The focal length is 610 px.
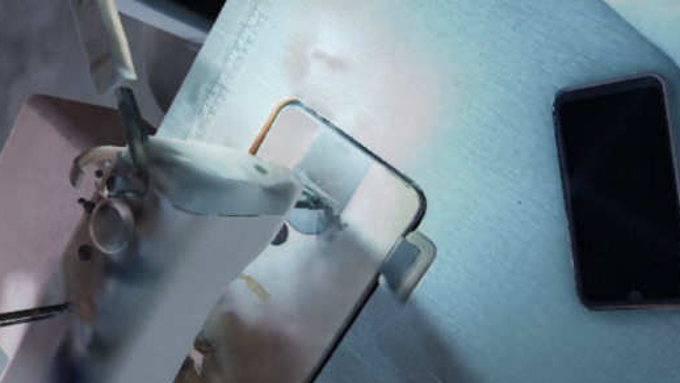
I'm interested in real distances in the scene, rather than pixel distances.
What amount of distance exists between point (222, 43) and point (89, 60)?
26.4 cm

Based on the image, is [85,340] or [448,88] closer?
[85,340]

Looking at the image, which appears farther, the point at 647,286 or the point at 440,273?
the point at 440,273

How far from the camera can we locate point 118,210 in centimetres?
35.6

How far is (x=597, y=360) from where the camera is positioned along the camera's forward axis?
0.465m

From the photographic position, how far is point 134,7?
0.827 meters

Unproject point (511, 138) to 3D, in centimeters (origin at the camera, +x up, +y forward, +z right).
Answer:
(4.3, 49.7, 13.7)

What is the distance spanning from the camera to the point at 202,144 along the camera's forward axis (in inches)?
16.62

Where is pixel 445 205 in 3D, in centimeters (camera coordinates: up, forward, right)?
(-1.2, 51.9, 8.9)

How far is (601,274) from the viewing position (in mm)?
456

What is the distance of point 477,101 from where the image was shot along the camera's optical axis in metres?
0.510

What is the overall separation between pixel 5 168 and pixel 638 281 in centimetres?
109.4

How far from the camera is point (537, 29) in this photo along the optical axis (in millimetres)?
491

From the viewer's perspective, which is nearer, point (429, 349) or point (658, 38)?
point (658, 38)

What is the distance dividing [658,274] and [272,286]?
1.077 feet

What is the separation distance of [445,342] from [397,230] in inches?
4.08

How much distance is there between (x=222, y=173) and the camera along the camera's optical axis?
38.8 cm
